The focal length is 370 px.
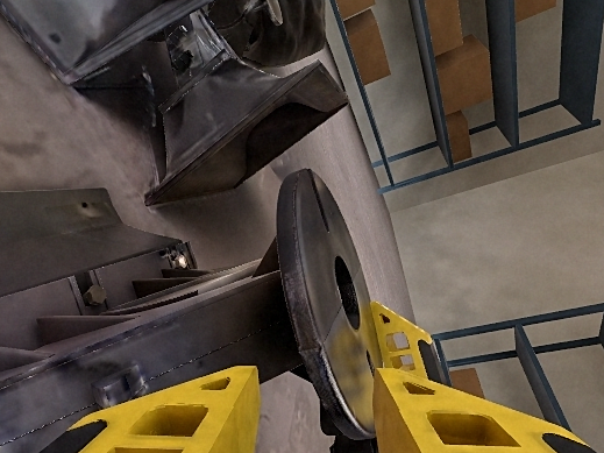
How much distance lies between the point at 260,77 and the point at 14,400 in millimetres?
310

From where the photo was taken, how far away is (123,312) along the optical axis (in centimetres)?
18.2

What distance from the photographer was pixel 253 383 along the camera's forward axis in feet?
0.274

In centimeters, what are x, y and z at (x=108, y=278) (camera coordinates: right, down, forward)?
(-12.2, 3.3, 22.3)

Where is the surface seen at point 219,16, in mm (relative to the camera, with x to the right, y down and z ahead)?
(-141, -344, 612)

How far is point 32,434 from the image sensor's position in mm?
120

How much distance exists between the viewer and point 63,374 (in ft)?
0.407

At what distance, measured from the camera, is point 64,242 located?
25.2 centimetres

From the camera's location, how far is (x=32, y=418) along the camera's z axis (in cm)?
12.0

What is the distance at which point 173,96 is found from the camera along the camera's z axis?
0.373m

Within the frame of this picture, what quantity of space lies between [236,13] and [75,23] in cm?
35.2

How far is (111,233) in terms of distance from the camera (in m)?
0.295

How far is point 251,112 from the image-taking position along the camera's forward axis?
351 mm

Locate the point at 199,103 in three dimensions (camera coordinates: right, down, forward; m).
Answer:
(-0.105, -0.122, 0.367)
